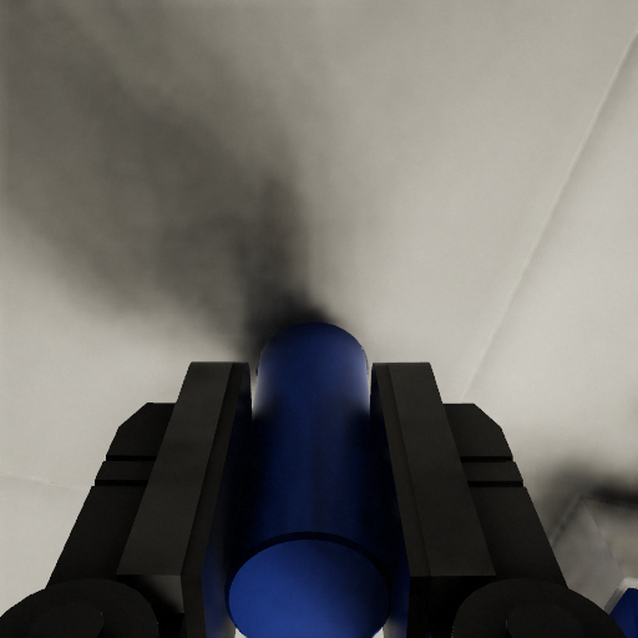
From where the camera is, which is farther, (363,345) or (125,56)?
(363,345)

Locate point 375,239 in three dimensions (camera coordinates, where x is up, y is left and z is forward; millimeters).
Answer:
(11, -8, 102)

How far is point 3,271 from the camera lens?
10.1 centimetres

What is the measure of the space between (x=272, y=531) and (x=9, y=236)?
5.7 centimetres

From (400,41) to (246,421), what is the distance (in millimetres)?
50

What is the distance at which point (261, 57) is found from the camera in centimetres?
9.0

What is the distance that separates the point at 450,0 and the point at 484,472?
56 mm

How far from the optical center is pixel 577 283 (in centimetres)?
12.3

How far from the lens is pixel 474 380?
0.131 metres

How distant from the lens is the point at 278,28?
0.089 meters

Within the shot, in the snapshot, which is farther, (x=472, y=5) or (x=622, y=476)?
(x=622, y=476)

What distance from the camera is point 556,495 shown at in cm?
14.4

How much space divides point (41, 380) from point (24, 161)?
33 millimetres

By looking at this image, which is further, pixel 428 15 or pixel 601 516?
pixel 601 516

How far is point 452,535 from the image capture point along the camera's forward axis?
0.200 feet

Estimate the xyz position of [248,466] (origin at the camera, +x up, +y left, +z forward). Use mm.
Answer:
(-17, 8, 83)

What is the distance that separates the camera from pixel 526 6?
0.090 metres
